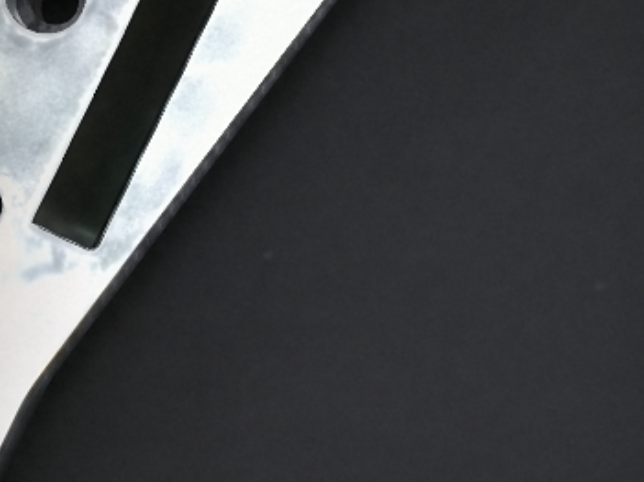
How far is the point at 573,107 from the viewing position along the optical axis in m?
0.278

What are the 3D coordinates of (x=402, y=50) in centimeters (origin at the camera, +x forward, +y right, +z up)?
(27.8, 1.6, 3.7)

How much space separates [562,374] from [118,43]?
0.106 metres

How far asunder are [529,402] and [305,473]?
46mm

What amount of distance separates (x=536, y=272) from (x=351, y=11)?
0.062 m

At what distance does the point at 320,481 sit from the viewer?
279 millimetres

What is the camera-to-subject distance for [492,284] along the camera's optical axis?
0.915ft

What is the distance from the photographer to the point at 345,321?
0.915 ft

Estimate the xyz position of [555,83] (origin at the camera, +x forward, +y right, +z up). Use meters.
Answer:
(0.278, 0.046, 0.031)

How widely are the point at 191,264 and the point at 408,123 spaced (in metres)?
0.050

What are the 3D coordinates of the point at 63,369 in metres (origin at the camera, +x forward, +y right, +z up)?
(0.278, -0.049, -0.024)

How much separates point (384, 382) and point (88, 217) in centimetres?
6.5

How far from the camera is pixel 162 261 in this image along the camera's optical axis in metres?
0.278

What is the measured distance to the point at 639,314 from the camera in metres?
0.279

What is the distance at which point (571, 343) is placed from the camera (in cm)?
27.9

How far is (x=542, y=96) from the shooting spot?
27.8 centimetres

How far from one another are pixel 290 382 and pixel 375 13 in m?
0.073

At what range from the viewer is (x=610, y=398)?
280mm
